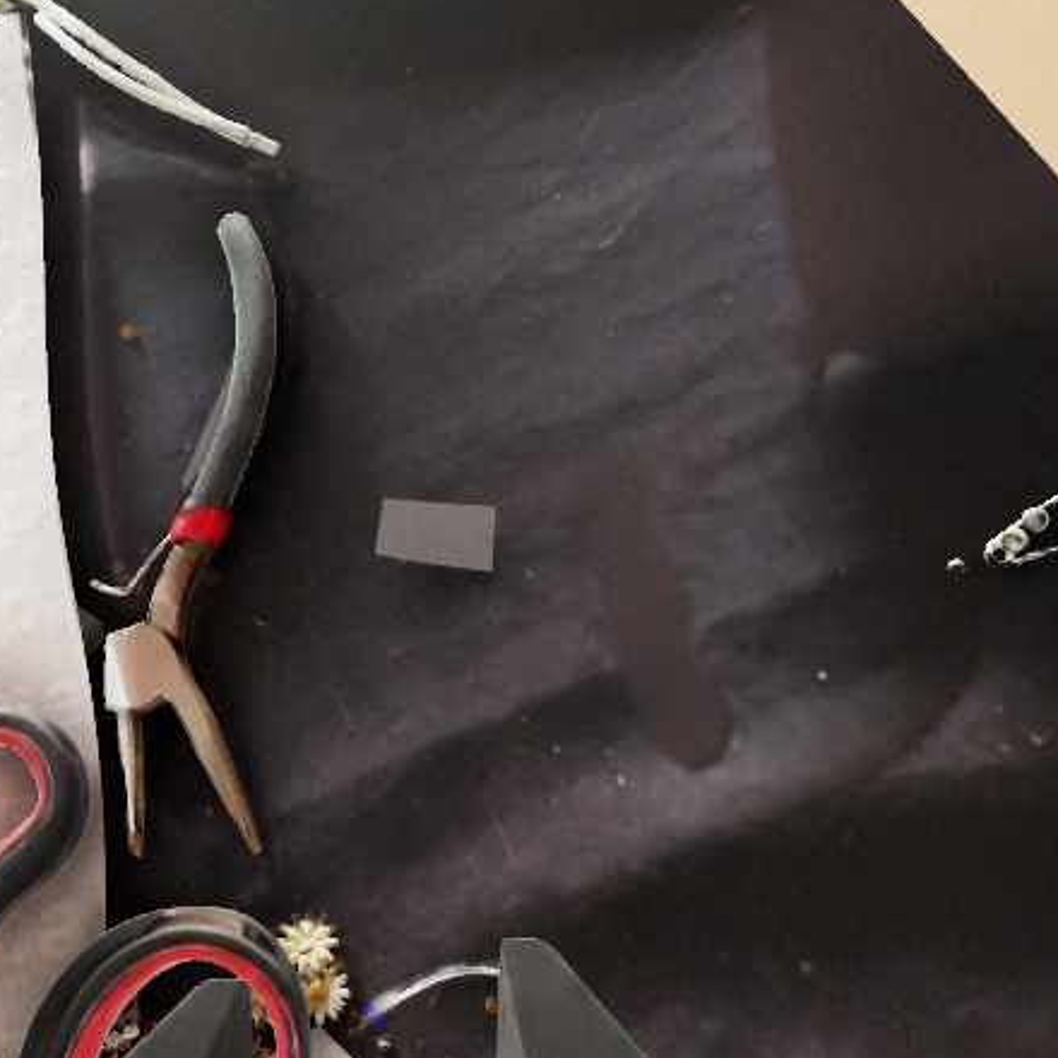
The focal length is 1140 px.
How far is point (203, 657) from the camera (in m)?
0.200
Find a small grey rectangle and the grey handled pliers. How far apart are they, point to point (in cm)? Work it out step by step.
Small grey rectangle: at (424, 522), depth ≈ 19.8 cm
Grey handled pliers: at (133, 684), depth ≈ 19.5 cm
Offset across the image ≈ 5.7 cm
Depth offset = 19.8 - 19.5 = 0.3 cm
Total distance = √(offset across the image² + depth offset²) = √(5.7² + 0.3²) = 5.7 cm
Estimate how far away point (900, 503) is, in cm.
18.9
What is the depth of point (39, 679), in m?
0.193
